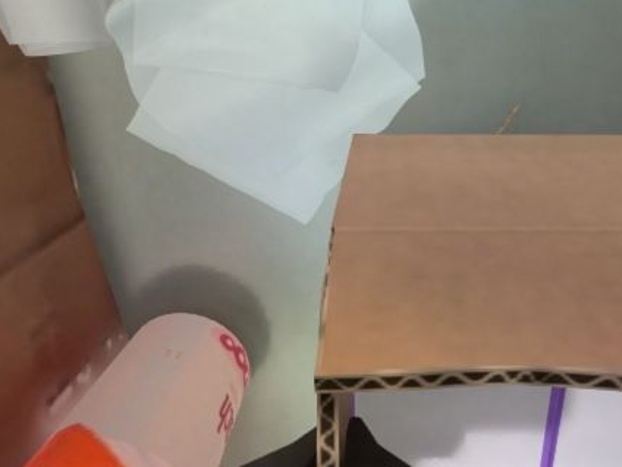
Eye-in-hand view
distance from the point at [508, 119] to the brown box seen at [465, 276] (millimetres) ... 233
distance from the point at [96, 279] to the point at [487, 172] (millimetres) ... 274
distance from the point at [600, 439] to the point at [43, 315] (millimetres) ... 281
distance from the point at [6, 196] to the point at [599, 326] (millimetres) ... 290
sensor-to-brown box seen at [465, 276] distance (millimetres) ... 110
